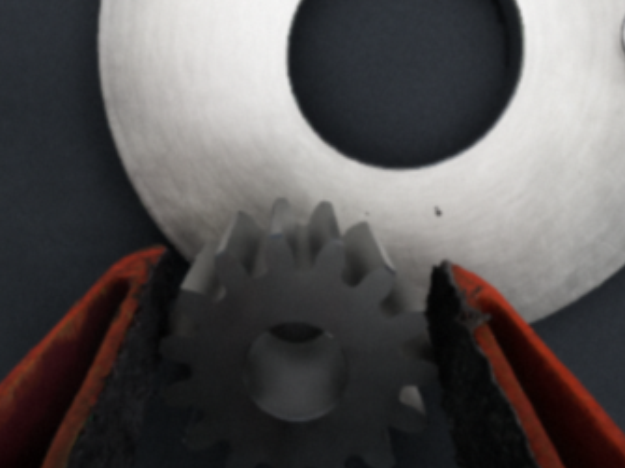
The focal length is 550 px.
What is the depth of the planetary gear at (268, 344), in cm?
8.5
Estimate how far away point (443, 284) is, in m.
0.088
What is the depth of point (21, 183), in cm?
14.0
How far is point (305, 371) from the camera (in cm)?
9.6
